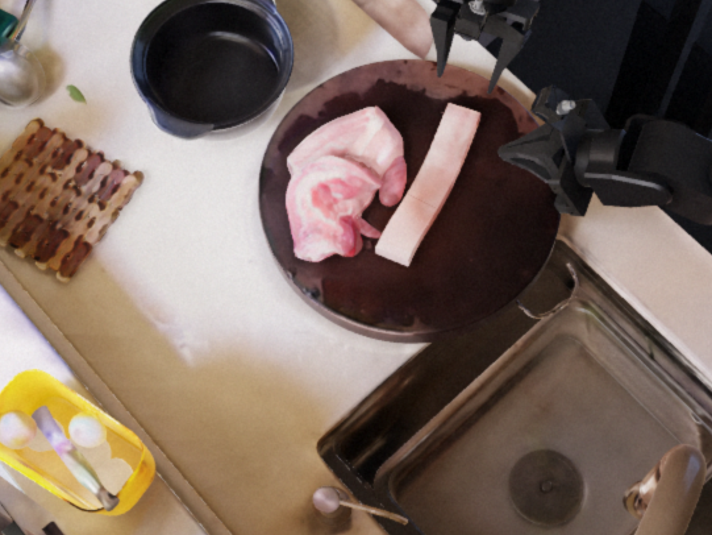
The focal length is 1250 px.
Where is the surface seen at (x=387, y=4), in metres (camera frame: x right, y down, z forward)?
(0.038, -0.317, 1.495)

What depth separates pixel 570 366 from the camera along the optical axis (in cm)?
148.1

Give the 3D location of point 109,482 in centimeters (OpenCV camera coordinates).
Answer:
(-21.7, 19.0, 112.1)

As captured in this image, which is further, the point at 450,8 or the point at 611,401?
the point at 611,401

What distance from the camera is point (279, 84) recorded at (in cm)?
138.4

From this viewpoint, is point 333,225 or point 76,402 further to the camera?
point 333,225

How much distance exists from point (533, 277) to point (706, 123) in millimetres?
678

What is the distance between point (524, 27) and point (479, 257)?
0.823ft

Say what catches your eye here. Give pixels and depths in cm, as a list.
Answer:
- wooden trivet [40, 177]: 142.7 cm
- black pot [212, 78]: 146.3 cm

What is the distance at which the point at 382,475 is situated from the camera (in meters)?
1.363

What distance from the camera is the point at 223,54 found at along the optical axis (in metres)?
1.474

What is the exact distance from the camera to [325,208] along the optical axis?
1.332 m

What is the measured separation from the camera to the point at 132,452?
1.163 metres

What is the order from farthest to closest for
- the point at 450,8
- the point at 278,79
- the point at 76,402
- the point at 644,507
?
the point at 278,79 → the point at 450,8 → the point at 76,402 → the point at 644,507

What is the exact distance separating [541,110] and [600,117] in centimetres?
11.3

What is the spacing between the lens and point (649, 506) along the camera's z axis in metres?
0.840

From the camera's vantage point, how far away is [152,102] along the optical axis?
1.371 metres

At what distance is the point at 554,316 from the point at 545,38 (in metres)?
0.797
